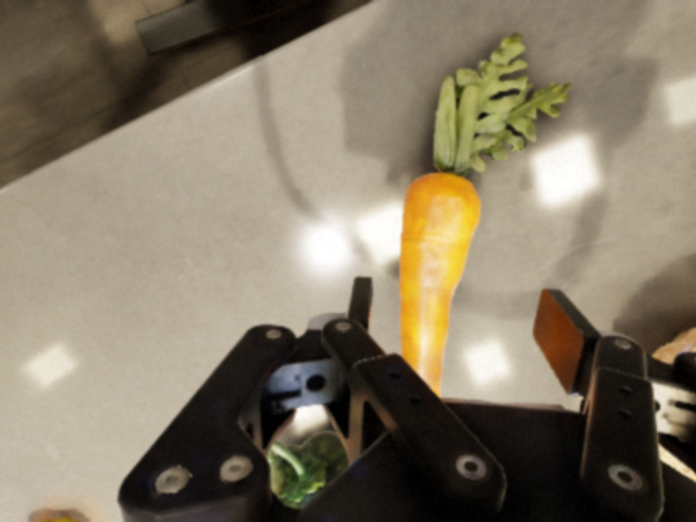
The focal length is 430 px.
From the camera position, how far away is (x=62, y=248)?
0.894 feet

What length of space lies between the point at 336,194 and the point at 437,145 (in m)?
0.065

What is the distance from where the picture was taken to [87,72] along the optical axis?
1.111m

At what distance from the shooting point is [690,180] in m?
0.230

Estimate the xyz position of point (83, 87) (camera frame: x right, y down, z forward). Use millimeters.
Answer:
(-660, -435, 1124)

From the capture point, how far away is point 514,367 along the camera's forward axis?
28.2cm

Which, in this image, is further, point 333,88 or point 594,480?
point 333,88

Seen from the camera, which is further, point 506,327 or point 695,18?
point 506,327

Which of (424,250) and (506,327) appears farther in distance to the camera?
(506,327)

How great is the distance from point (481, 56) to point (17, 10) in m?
1.300

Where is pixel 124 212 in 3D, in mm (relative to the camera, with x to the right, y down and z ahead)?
(-130, -28, 261)

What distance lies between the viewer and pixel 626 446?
0.246ft

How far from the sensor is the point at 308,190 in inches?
9.77

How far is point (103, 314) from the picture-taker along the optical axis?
28.8 centimetres

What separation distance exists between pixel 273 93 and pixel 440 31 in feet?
0.301

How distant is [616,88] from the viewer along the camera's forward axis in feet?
0.710

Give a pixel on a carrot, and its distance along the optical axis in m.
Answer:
[436, 248], 0.207 m

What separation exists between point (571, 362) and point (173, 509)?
0.115 metres
